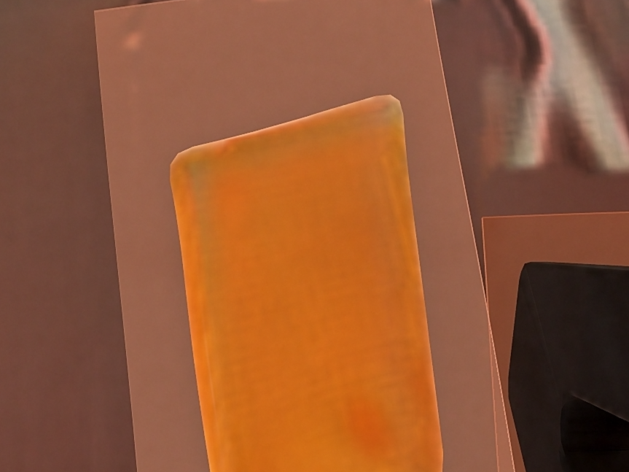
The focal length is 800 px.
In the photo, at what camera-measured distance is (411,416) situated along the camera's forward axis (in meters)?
0.118

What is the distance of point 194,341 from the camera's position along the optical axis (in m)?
0.120

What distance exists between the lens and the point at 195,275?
122 millimetres

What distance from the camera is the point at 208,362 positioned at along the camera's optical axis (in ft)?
0.385

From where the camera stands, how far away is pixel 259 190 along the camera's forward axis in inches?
4.96

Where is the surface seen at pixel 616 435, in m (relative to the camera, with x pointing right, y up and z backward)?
(0.024, -0.016, -0.063)

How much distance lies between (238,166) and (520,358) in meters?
0.065

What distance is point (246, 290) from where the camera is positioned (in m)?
0.121

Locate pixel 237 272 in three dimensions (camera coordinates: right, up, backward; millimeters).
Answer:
(-12, -6, -121)

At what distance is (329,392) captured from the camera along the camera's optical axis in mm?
118

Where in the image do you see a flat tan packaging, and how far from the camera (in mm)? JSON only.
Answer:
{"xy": [280, 438], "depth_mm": 114}

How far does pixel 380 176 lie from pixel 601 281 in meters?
0.076

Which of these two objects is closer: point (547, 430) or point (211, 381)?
point (547, 430)

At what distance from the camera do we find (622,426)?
0.208 ft

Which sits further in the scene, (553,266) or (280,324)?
(280,324)

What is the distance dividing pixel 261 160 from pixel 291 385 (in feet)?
0.118

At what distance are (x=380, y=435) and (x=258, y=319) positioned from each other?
2.5 centimetres
